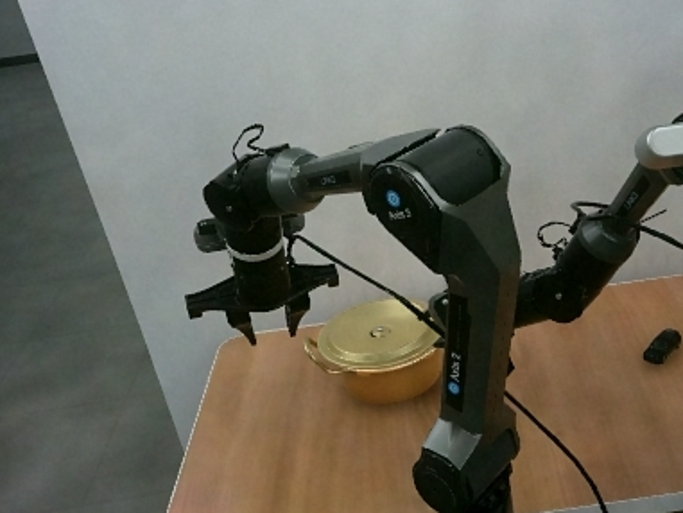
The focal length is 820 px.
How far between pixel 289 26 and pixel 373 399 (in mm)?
495

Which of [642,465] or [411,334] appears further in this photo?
[411,334]

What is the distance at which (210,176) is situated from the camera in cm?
118.9

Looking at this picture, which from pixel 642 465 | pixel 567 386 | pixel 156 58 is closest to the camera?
pixel 642 465

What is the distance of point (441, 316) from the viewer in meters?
0.88

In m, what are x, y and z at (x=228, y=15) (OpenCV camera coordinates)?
(-0.141, -0.309, 1.084)

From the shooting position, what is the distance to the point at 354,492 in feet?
3.08

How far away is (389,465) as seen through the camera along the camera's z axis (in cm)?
96.5

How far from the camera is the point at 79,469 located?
2.31m

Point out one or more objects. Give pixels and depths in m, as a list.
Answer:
- gold pot (404,382): 1.047 m

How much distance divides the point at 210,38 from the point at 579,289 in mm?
595

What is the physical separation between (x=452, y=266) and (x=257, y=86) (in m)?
0.60

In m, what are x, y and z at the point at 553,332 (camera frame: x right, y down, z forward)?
(0.301, 0.109, 1.140)

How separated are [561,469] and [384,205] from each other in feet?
1.50

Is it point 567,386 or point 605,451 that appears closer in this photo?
point 605,451

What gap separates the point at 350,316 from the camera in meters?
1.14

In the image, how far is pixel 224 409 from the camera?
113.1 centimetres

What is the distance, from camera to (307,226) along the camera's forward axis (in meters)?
1.22
